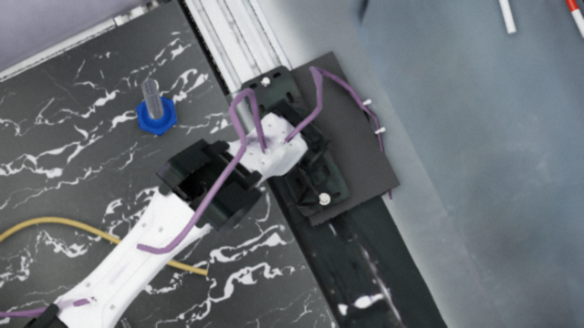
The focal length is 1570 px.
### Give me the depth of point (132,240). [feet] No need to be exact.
5 ft

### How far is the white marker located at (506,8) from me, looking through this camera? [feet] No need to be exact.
7 ft

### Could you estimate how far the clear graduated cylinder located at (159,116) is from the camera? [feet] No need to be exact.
7 ft

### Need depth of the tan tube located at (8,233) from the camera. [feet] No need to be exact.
7 ft

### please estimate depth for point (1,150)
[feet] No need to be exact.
7 ft

